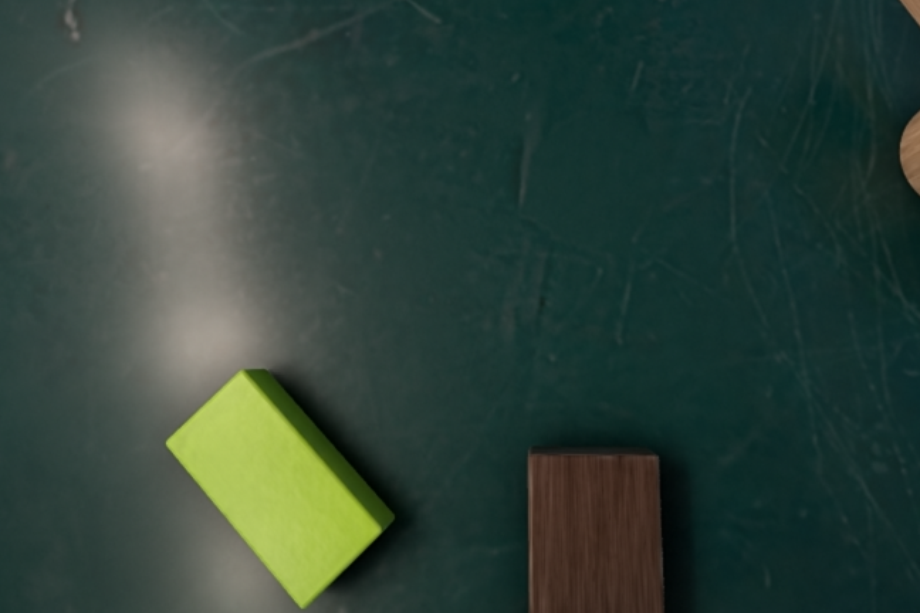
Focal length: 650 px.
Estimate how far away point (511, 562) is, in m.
0.153
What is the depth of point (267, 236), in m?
0.169
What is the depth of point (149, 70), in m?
0.178
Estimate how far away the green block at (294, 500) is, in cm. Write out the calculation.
Physical size: about 4.9 cm
Edges: (207, 401), (350, 564)
Size in the image = sqrt((350 - 207)^2 + (564 - 401)^2) = 217 px
Distance from the camera = focal length * physical size / size in the image = 650 * 4.9 / 217 = 14.7 cm
